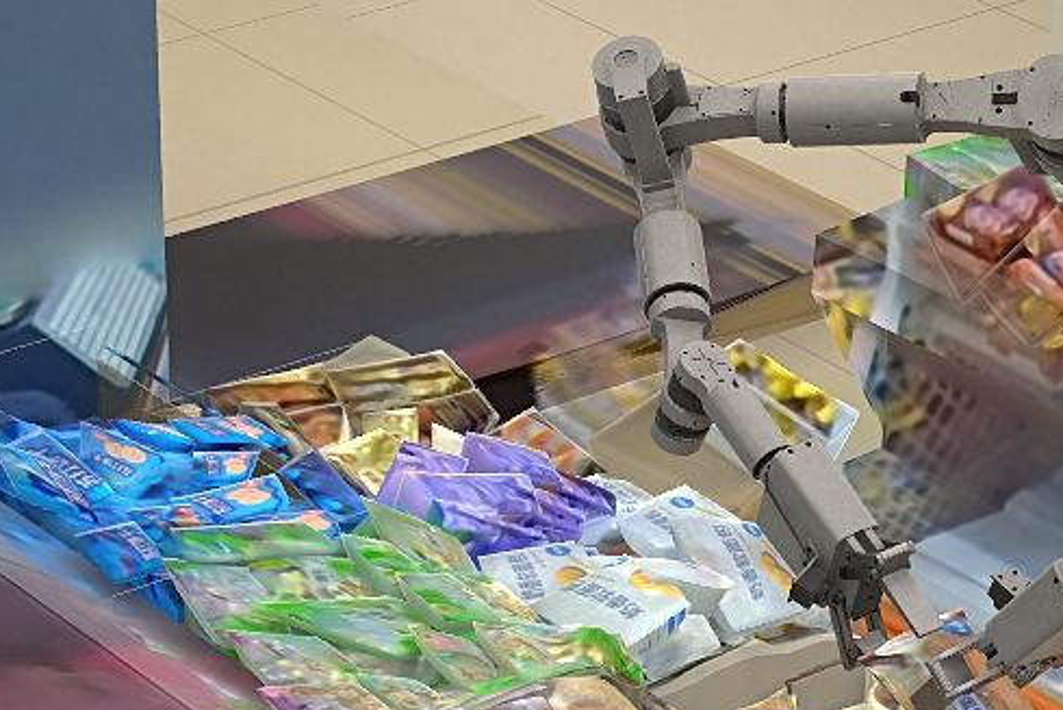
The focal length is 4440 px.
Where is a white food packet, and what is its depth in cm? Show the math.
Location: (710, 593)
Endpoints: (640, 568), (720, 600)
Span in the image = √((720 - 640)² + (600 - 568)²) = 86 px
Physical span ≈ 7.2 cm
Distance = focal length × physical span / span in the image = 4440 × 7.2 / 86 = 371.7 cm
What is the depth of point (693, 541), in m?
3.713
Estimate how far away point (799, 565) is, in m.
3.524
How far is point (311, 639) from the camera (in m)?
3.562
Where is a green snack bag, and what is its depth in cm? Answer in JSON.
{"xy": [517, 661], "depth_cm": 349.8}
